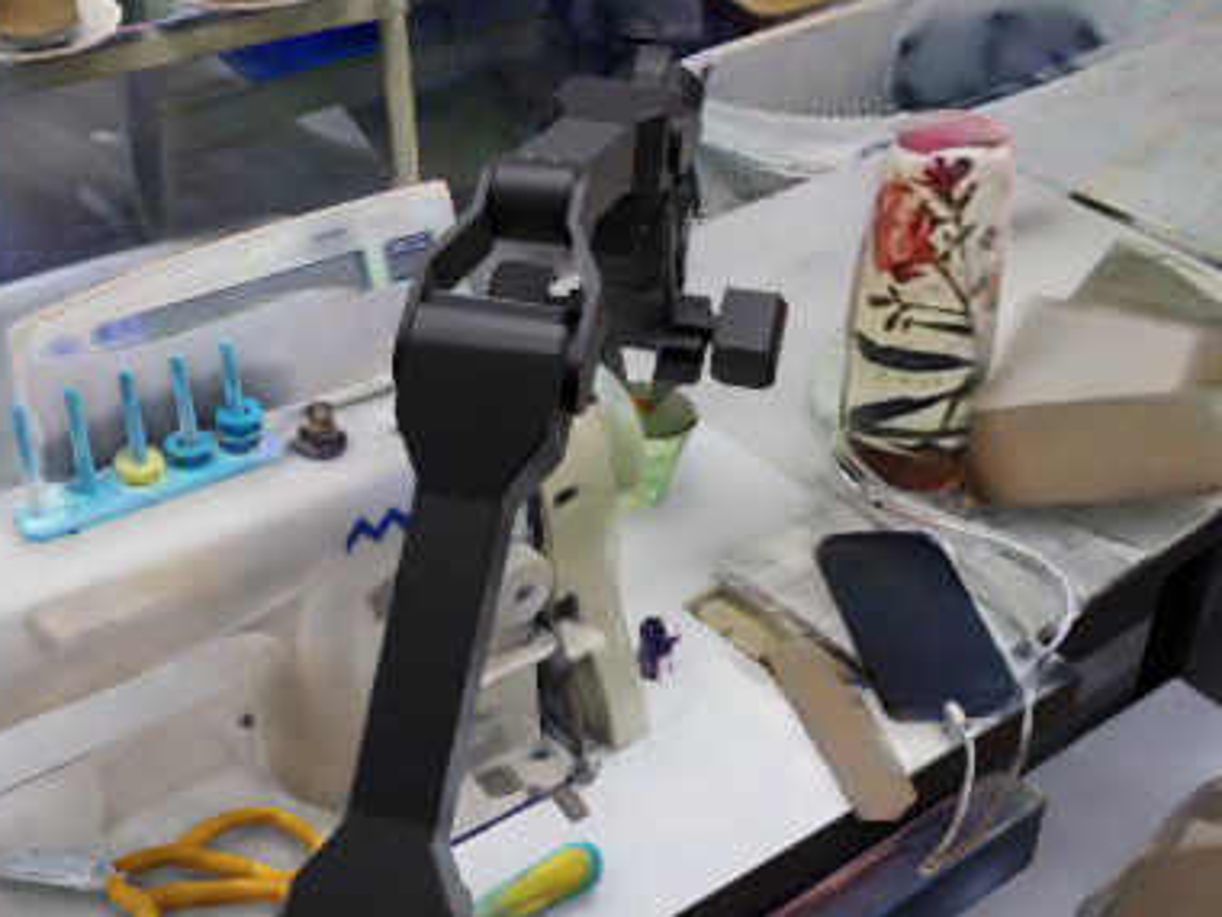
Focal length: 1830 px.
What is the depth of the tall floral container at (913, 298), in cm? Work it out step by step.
Real span ≈ 9.4 cm
Edge pixels: (849, 291), (999, 309)
Span in pixels = sqrt((999 - 849)^2 + (309 - 291)^2) = 151 px
Distance from the camera = focal length * real span / span in pixels = 1830 * 9.4 / 151 = 113.9 cm
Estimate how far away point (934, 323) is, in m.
1.130
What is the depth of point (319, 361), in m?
0.910
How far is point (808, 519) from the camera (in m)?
1.195
